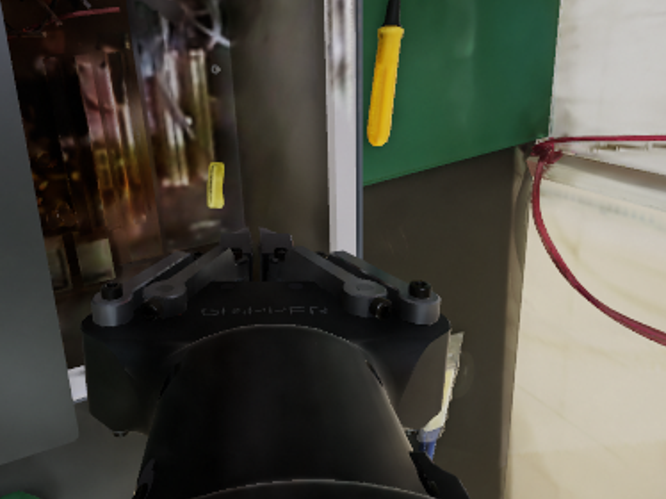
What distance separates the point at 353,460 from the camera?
0.065 metres

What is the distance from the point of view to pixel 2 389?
0.560 feet

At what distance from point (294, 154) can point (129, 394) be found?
191mm

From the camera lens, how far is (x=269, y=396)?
0.073 m

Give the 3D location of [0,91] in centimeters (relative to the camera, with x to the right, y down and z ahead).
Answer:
(-10.9, -5.2, 13.6)

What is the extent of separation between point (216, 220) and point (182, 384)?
0.929ft

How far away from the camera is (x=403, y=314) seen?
0.126 metres

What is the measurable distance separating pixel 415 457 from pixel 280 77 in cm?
23.1

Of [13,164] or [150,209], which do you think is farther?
[150,209]

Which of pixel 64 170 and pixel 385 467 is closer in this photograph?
pixel 385 467

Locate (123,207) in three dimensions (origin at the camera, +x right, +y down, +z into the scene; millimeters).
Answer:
(-143, -29, 305)

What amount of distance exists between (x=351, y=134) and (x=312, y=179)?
0.161 feet

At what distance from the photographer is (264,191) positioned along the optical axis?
32.3 cm

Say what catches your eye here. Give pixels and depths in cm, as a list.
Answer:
- yellow screwdriver (380, 132): 40.5 cm

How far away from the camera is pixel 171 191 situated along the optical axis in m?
0.328

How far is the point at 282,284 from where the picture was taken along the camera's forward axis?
14.3 centimetres

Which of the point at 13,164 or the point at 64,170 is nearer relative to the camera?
the point at 13,164

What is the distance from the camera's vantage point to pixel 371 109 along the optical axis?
403 millimetres
